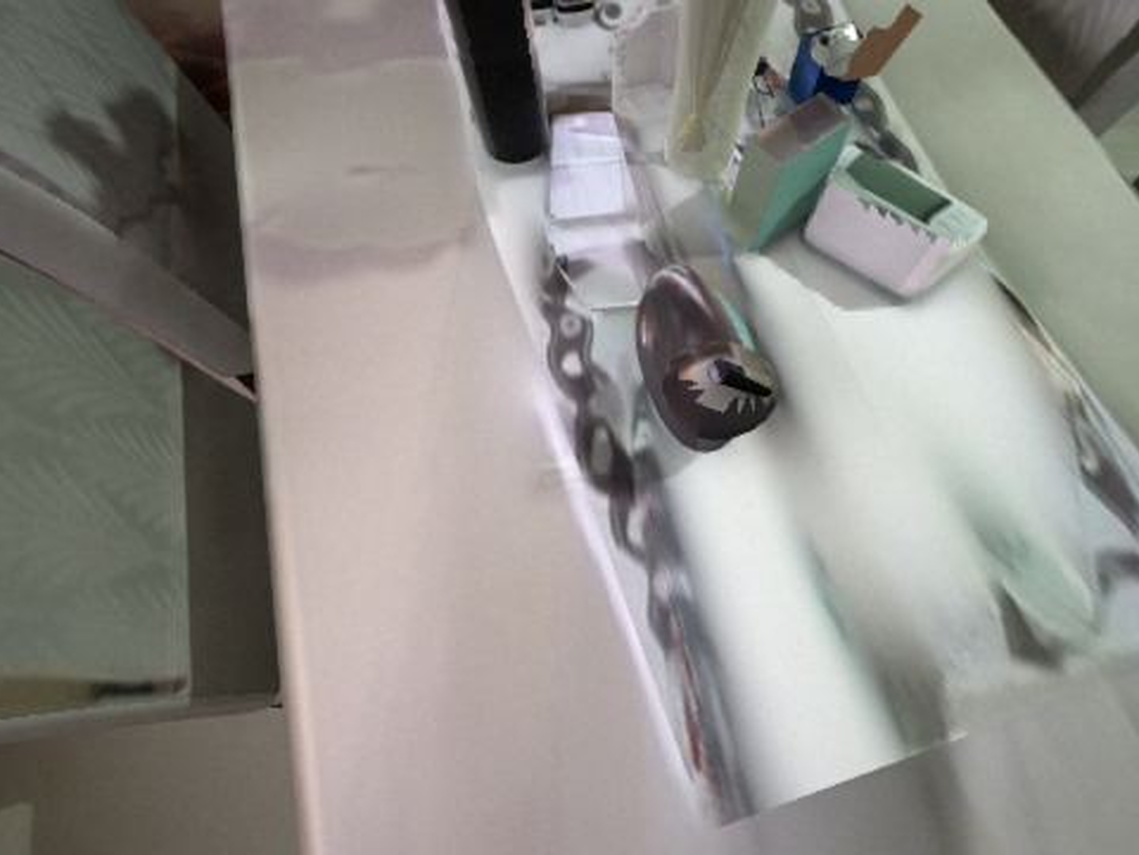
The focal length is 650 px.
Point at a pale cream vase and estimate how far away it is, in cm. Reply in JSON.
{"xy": [710, 77], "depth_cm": 56.1}
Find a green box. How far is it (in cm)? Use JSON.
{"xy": [800, 150], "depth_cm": 53.5}
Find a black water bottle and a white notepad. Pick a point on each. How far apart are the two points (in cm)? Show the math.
Black water bottle: pixel (506, 79), depth ~ 59.3 cm
White notepad: pixel (580, 181), depth ~ 66.4 cm
Difference in the image plane ~ 9.5 cm
Depth difference = 66.4 - 59.3 = 7.1 cm
Straight-line distance = sqrt(difference in the image plane**2 + depth difference**2) = sqrt(9.5**2 + 7.1**2) = 11.9 cm
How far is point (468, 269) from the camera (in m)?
0.640
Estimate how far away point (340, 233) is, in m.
0.662
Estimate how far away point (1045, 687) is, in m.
0.477
